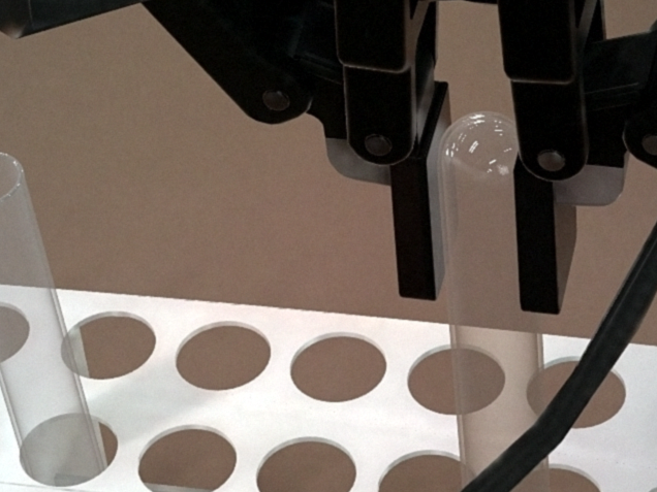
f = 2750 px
> I'd like the distance from the camera to the clear test tube @ (27, 302).
About 0.601 m.
> Report the point-to-point distance between the clear test tube @ (27, 302) and point (334, 232).
About 0.239 m.
> Checking: how far is point (520, 451) from my camera right now?
About 0.407 m.
> How far away from the viewer does point (426, 439) sit?
About 0.636 m.
> Identify whichever of point (617, 468) and point (334, 232) lies farther from the camera.
Point (334, 232).
> Depth to point (481, 101), please.
About 0.867 m.
> What distance separates point (245, 454) from the camera?
About 0.636 m.
> How far away from the viewer does point (399, 383) sit?
About 0.648 m.
